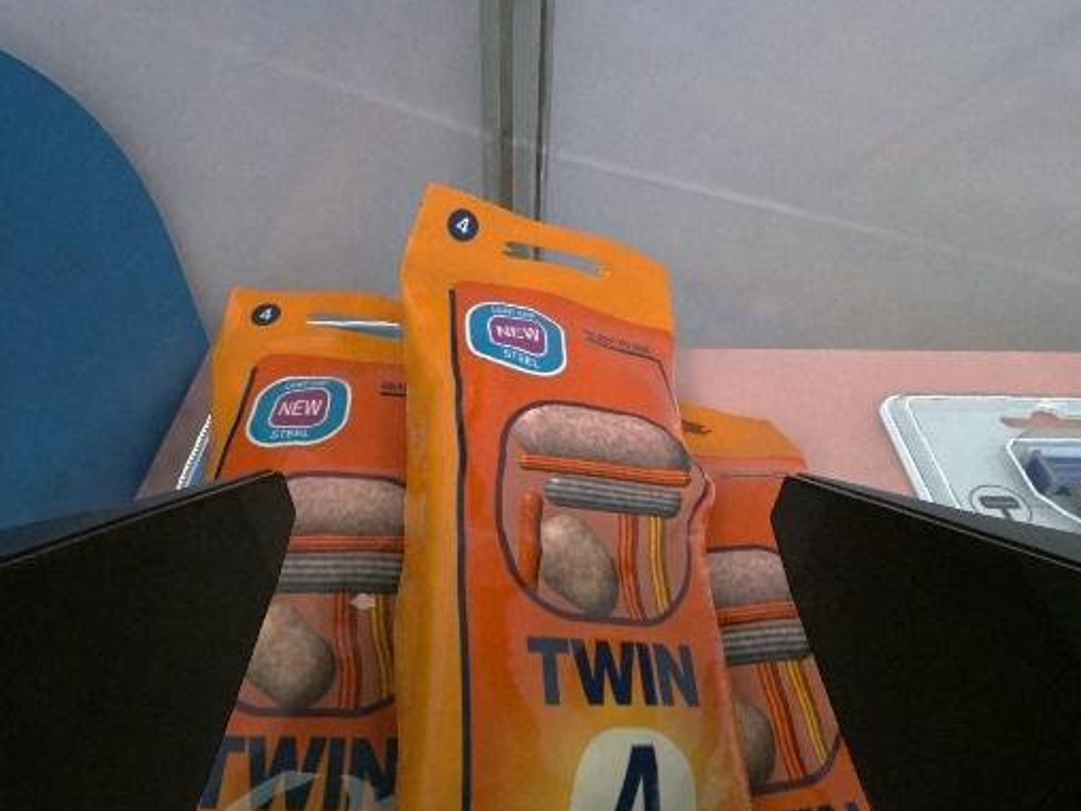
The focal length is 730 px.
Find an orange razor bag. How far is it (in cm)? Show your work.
Pixel: (558, 473)
Opposite edges: (404, 521), (708, 521)
Span in pixels = 708 - 404 = 304 px
True span ≈ 6.3 cm
Depth = focal length * true span / span in pixels = 730 * 6.3 / 304 = 15.1 cm
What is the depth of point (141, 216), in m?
0.208
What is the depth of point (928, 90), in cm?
30.8
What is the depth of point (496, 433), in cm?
14.2
